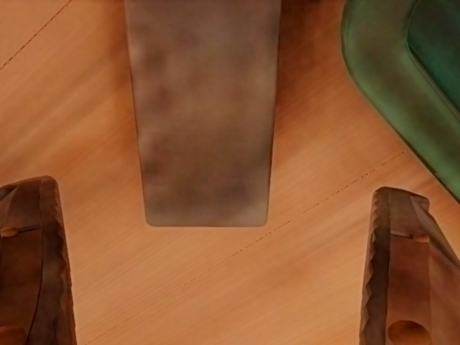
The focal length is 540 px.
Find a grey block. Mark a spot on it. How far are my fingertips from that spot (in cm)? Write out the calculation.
Where the fingertips would meet: pixel (217, 212), depth ≈ 16.3 cm
Grey block: pixel (198, 67), depth ≈ 19.4 cm
Ahead = object depth - fingertip depth = 19.4 - 16.3 = 3.1 cm
Right of the fingertips ≈ -0.8 cm
Down from the fingertips ≈ -5.0 cm
Distance = √(ahead² + right² + down²) = √(3.1² + (-0.8)² + (-5.0)²) = 5.9 cm
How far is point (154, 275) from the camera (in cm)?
30.5
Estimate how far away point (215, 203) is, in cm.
23.1
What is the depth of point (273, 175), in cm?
26.5
